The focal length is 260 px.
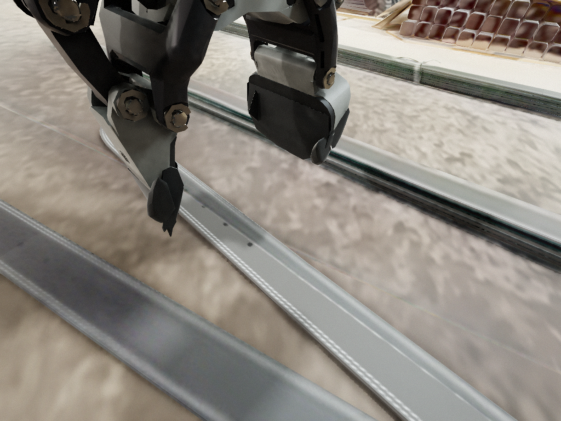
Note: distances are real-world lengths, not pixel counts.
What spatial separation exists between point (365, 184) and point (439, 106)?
264mm

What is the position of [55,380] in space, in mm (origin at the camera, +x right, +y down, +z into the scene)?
(-101, 76, 117)

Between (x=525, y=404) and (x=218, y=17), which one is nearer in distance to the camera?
(x=218, y=17)

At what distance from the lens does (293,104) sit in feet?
0.439

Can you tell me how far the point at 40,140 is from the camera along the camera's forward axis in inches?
10.20

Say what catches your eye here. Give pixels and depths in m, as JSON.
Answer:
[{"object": "long dark strip", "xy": [453, 214], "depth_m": 0.209}]

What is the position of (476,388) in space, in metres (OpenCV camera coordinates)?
(0.094, 0.086, 0.126)

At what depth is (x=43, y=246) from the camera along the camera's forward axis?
6.52 inches

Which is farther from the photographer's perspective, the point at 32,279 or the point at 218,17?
the point at 32,279

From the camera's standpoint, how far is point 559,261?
0.601 feet

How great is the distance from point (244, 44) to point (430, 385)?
0.680 meters

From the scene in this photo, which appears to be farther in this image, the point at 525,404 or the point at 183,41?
the point at 525,404

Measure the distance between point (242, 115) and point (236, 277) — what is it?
0.647ft

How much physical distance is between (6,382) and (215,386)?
3.64 inches

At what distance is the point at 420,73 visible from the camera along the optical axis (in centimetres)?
45.6

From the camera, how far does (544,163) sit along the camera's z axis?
293 mm

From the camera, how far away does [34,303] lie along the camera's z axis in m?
0.141

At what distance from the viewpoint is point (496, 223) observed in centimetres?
19.4
